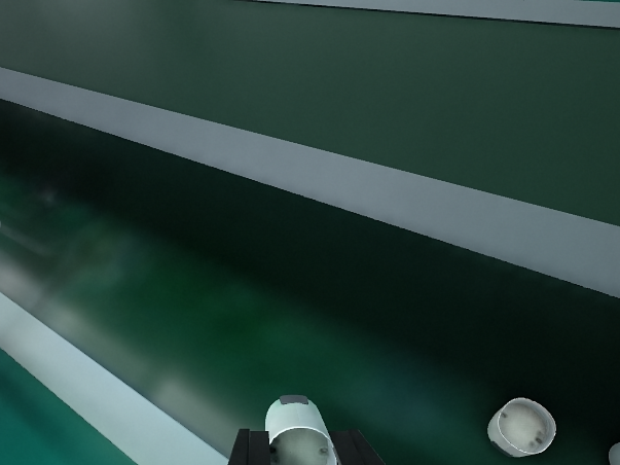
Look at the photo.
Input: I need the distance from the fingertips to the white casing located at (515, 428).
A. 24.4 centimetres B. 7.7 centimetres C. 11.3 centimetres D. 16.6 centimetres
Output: D
